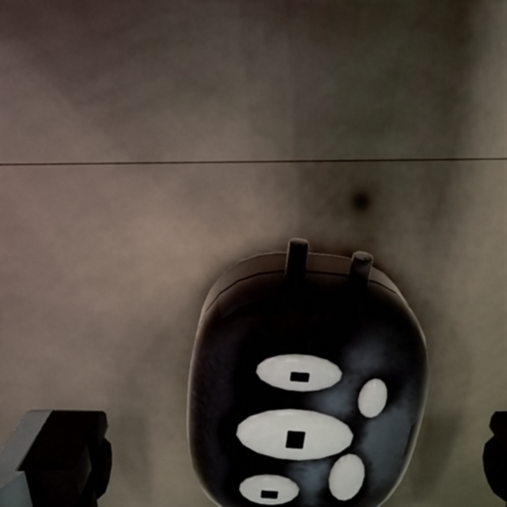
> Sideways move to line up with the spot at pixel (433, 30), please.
3 cm right or so.
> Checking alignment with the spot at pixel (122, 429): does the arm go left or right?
Confirmed: left.
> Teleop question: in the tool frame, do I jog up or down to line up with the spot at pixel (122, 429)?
Move down.
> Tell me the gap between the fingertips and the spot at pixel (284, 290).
I'd put it at 3 cm.
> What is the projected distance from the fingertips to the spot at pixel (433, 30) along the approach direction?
3 cm forward.
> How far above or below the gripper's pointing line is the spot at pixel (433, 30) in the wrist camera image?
About 8 cm up.
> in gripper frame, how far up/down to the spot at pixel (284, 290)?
It's 3 cm up in the gripper's frame.
